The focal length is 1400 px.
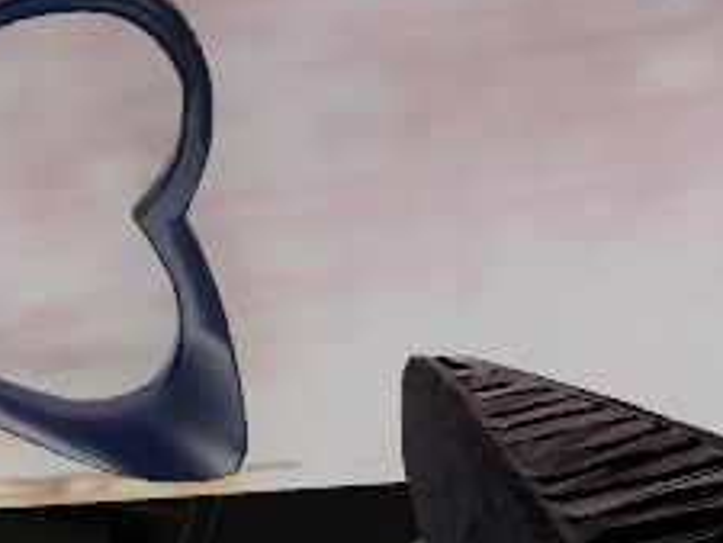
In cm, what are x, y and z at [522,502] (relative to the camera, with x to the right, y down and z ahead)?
(1.1, 1.6, 10.3)

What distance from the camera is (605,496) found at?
10.5 centimetres

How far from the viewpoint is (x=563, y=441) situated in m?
0.114

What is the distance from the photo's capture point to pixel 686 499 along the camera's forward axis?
104mm

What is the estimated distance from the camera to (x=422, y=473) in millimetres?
133

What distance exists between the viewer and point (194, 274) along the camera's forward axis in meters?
0.191

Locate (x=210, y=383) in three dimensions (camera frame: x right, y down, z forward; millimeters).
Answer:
(-21, 15, 194)

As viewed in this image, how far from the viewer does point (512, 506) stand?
0.344 ft

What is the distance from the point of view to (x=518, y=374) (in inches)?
5.16

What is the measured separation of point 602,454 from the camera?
0.112 meters

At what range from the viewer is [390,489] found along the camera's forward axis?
31.07 inches

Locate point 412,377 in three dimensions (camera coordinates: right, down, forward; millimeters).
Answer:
(5, 10, 137)
